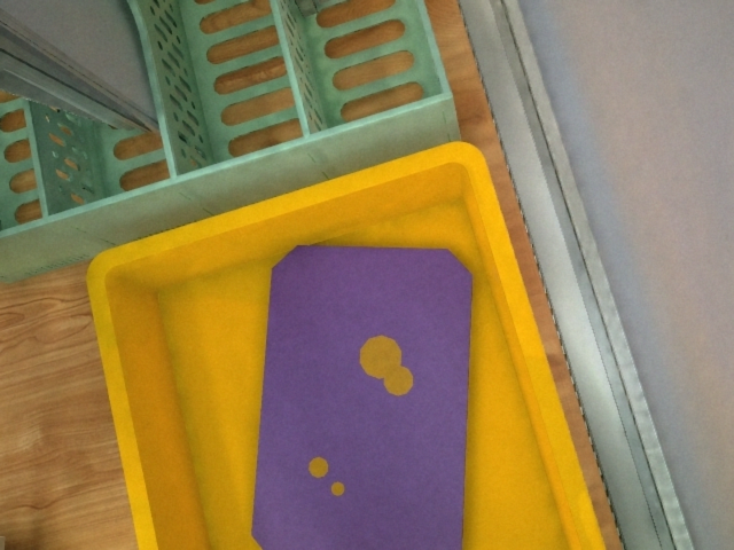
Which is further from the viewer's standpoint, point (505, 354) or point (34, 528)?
point (34, 528)

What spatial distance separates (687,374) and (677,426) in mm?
77

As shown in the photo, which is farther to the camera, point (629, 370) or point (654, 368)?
point (629, 370)

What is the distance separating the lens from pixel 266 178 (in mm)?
506

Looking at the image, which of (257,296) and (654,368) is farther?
(257,296)

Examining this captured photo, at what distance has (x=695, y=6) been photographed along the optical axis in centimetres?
25.1

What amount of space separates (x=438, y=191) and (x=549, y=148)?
0.360ft

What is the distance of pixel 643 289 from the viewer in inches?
17.82

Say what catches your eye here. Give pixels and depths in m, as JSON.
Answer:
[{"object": "green divided basket", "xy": [176, 202], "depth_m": 0.507}, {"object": "cover", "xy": [367, 344], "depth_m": 0.519}]

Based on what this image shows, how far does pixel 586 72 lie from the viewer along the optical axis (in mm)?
439

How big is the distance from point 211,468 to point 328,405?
89mm

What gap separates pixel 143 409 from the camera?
49.6 centimetres

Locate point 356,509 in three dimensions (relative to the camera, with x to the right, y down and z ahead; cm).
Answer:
(-0.7, 14.3, 50.4)

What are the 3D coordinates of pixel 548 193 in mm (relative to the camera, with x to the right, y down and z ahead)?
(125, -56, 569)

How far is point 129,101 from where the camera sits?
0.449m

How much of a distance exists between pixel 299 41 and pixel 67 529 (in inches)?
14.03

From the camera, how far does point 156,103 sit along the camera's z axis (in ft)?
1.587

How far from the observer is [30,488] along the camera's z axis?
55.5 cm
